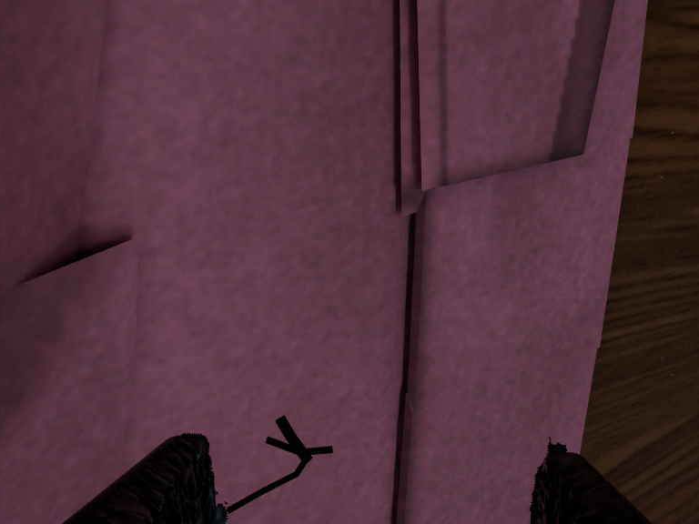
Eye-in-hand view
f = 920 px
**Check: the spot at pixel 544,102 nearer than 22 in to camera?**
Yes.

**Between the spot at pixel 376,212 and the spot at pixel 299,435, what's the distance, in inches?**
approx 2.4 in

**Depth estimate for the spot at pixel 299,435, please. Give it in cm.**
Depth: 23.6 cm.

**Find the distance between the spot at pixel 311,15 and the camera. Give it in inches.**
I'd say 7.6 in.

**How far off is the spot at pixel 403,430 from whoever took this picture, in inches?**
That's 10.1 in.

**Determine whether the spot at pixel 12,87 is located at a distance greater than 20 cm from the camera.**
No.

